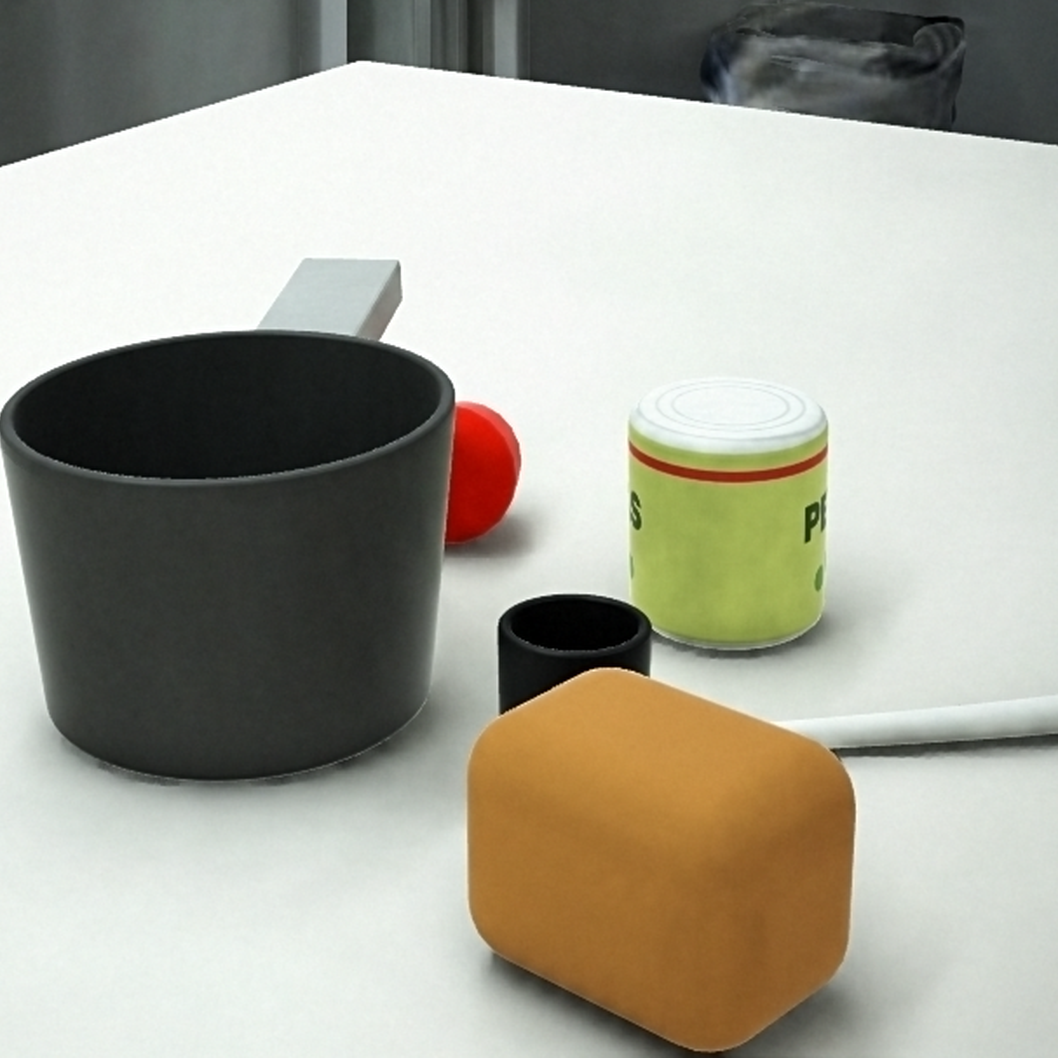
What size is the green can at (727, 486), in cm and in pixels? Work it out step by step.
True size ≈ 6.4 cm
Opposite edges: (727, 376), (727, 649)
Size in pixels = 649 - 376 = 273 px
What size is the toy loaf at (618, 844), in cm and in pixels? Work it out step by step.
True size ≈ 6.7 cm
Opposite edges: (467, 788), (850, 930)
Size in pixels = √((850 - 467)² + (930 - 788)²) = 408 px
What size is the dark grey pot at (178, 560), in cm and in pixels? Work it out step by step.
True size ≈ 8.9 cm
Opposite edges: (21, 566), (449, 489)
Size in pixels = √((449 - 21)² + (566 - 489)²) = 435 px
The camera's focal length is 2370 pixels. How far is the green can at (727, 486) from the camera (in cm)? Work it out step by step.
Distance = focal length · true size / size in pixels = 2370 · 6.4 / 273 = 55.6 cm
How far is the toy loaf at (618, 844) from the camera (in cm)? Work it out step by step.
Distance = focal length · true size / size in pixels = 2370 · 6.7 / 408 = 38.9 cm
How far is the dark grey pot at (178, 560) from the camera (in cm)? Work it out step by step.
Distance = focal length · true size / size in pixels = 2370 · 8.9 / 435 = 48.5 cm
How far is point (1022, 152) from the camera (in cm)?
93.8
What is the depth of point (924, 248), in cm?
82.0
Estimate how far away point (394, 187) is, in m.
0.930
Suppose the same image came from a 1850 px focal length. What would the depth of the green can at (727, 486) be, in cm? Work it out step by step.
Distance = focal length · true size / size in pixels = 1850 · 6.4 / 273 = 43.4 cm
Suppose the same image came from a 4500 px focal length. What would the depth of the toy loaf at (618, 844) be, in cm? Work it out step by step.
Distance = focal length · true size / size in pixels = 4500 · 6.7 / 408 = 73.9 cm
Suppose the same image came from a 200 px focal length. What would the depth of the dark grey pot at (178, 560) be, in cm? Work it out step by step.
Distance = focal length · true size / size in pixels = 200 · 8.9 / 435 = 4.1 cm
